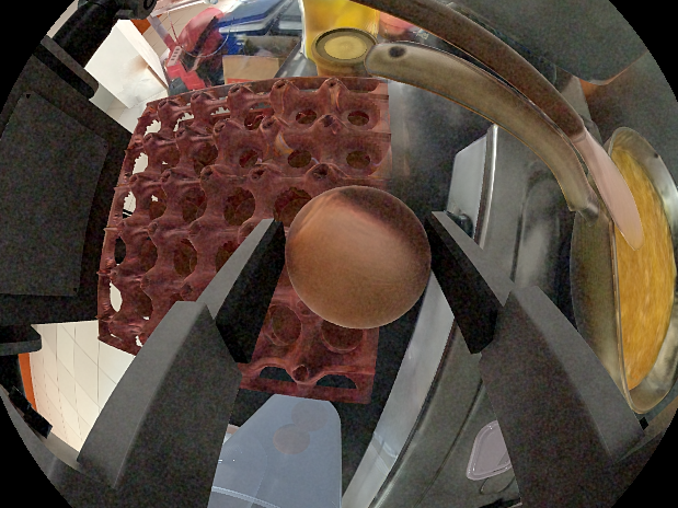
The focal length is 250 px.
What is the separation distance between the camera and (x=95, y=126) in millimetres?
206

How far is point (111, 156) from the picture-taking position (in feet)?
0.828

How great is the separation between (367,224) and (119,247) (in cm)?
80.2

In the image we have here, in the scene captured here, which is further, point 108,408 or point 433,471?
point 433,471

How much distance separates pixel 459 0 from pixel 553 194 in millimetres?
333

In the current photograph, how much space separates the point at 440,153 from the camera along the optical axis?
336 millimetres

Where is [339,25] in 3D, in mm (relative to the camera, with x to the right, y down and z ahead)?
(-1, -326, 260)

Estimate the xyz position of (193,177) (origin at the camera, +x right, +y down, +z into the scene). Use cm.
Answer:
(-13.4, -7.0, 20.1)

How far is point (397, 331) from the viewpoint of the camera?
30.8 centimetres

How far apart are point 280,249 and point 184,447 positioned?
0.194 feet

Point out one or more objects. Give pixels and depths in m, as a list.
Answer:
- brown egg (366,265): 0.053 m
- frying pan (601,302): 0.107 m
- red egg tray (332,136): 0.190 m
- spatula (462,26): 0.068 m

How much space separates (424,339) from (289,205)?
0.630 ft

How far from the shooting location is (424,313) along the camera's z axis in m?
0.268

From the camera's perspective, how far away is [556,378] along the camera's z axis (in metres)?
0.021

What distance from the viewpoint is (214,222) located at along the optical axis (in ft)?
0.619

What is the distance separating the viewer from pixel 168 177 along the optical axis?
0.183m

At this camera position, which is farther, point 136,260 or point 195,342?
point 136,260

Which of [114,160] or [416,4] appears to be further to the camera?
[114,160]
